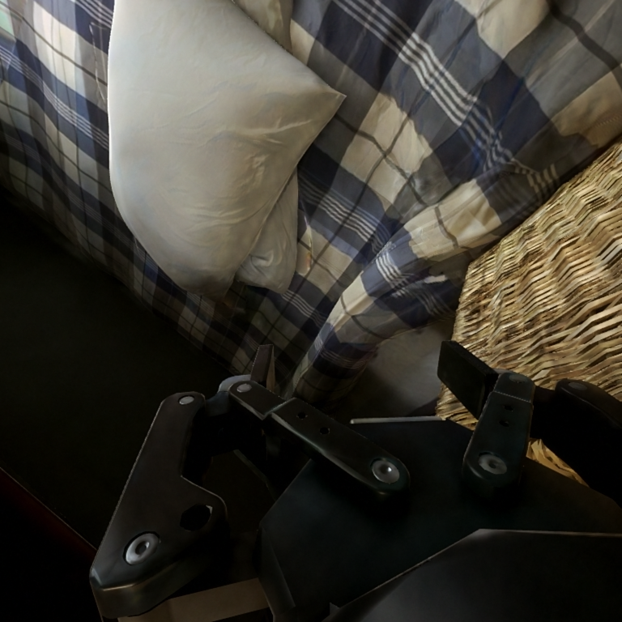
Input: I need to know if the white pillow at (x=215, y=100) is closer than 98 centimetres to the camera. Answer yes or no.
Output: yes
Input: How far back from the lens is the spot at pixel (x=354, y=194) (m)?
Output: 0.712 metres
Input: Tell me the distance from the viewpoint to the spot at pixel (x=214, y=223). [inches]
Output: 27.4 inches
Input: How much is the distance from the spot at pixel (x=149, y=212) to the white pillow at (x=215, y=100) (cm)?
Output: 33.7 centimetres
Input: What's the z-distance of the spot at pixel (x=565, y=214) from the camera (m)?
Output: 0.470 metres
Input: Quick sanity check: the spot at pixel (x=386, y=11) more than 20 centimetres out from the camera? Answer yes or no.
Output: yes
